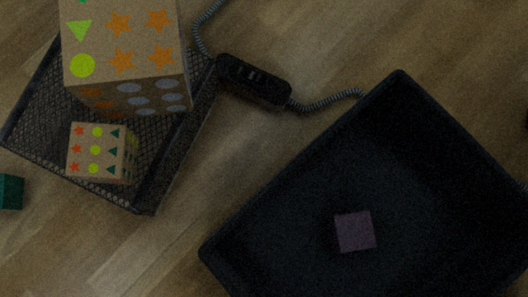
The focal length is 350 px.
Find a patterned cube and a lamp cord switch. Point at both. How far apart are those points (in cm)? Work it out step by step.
Patterned cube: at (119, 11), depth ≈ 16.4 cm
Lamp cord switch: at (275, 97), depth ≈ 26.3 cm
Offset in the image plane ≈ 9.0 cm
Depth offset = 26.3 − 16.4 = 9.9 cm
Distance = √(offset in the image plane² + depth offset²) = √(9.0² + 9.9²) = 13.4 cm
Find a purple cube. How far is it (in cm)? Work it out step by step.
Pixel: (356, 230)
Edge pixels: (327, 235), (373, 228)
Size in the image = √((373 − 327)² + (235 − 228)²) = 47 px
Actual size ≈ 3.3 cm
Distance from the camera = focal length × actual size ÷ size in the image = 350 × 3.3 ÷ 47 = 24.6 cm
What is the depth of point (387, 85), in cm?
20.8
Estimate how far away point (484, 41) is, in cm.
28.9
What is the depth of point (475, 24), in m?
0.291
